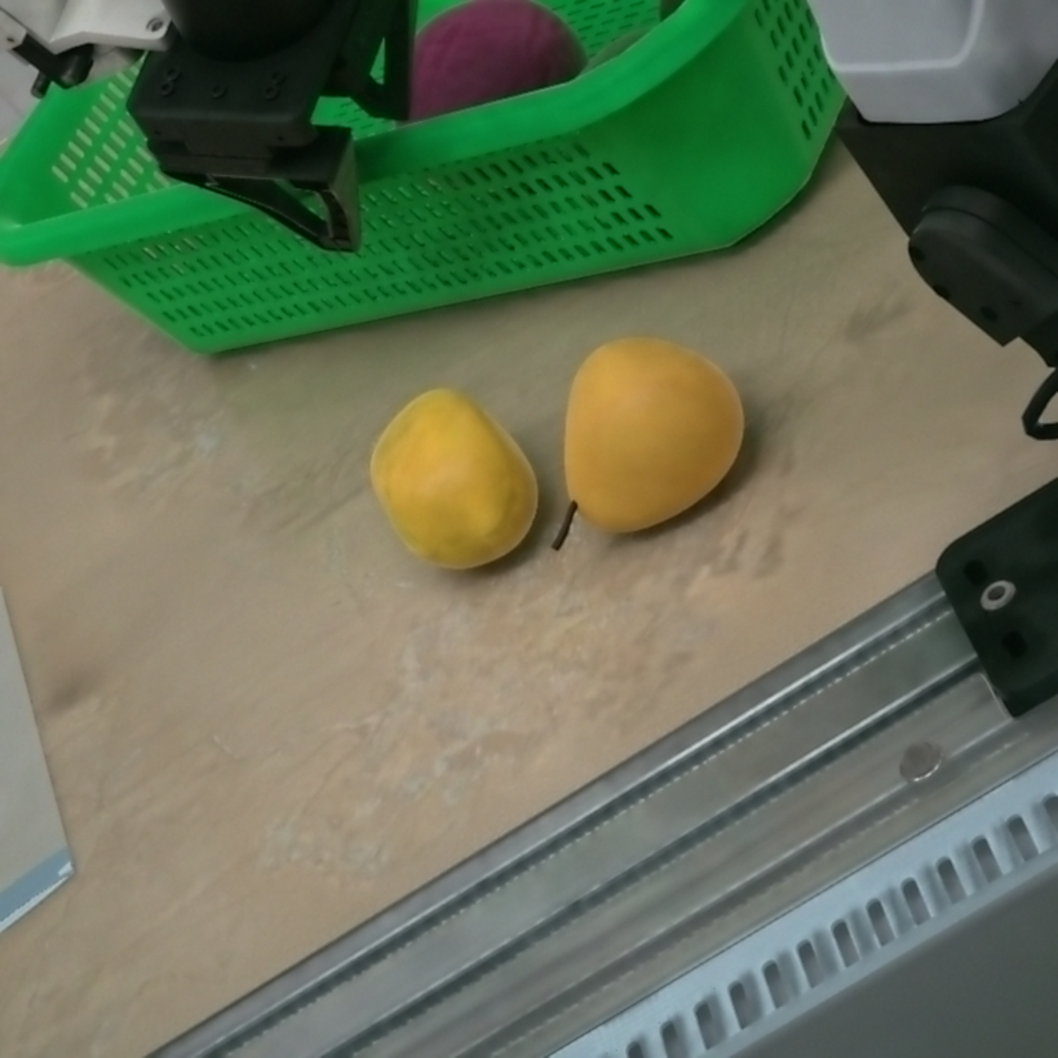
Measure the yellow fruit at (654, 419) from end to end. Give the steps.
Actual size ≈ 5.8 cm
Opposite edges: (642, 528), (664, 341)
Size in pixels = sqrt((664 - 642)^2 + (528 - 341)^2) = 188 px
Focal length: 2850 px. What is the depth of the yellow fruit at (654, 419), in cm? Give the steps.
Distance from the camera = focal length * actual size / size in pixels = 2850 * 5.8 / 188 = 87.9 cm
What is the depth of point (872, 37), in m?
0.669
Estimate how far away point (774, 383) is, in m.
0.914
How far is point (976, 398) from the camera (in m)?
0.849
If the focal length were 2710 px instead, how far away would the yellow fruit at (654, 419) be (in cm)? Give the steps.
Distance from the camera = focal length * actual size / size in pixels = 2710 * 5.8 / 188 = 83.6 cm
